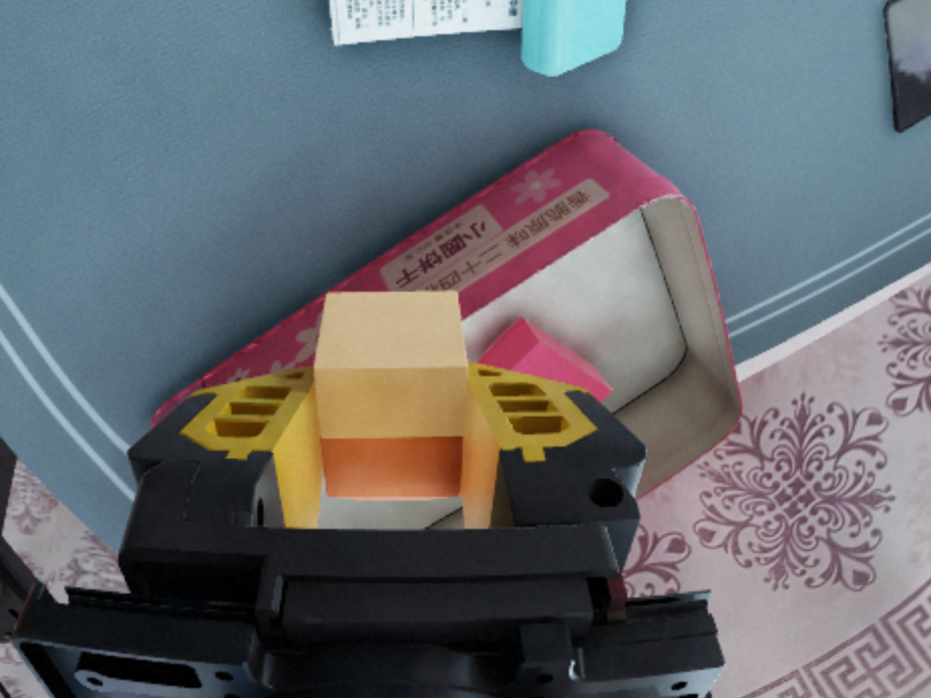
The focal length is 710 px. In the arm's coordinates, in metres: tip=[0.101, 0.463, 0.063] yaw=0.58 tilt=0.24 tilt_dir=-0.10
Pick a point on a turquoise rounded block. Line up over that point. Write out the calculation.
Turquoise rounded block: pixel (592, 17)
Going straight down, the gripper lands at: (387, 366)
Offset right in the image ≈ 0.088 m
Offset up in the image ≈ 0.064 m
Image right, in the arm's axes = (cos(yaw), sin(yaw)) = (cos(0.58), sin(0.58)) = (0.836, 0.548)
Image up, in the arm's axes = (-sin(yaw), cos(yaw)) = (-0.548, 0.836)
Move = offset right × image right + offset up × image up = 0.088 × (0.836, 0.548) + 0.064 × (-0.548, 0.836) = (0.038, 0.102) m
New position = tip + move = (0.101, 0.463) + (0.038, 0.102) = (0.139, 0.565) m
Length of the move = √(0.038² + 0.102²) = 0.109 m
Already lined up (within 0.02 m)? 0.109 ≥ 0.02, so no
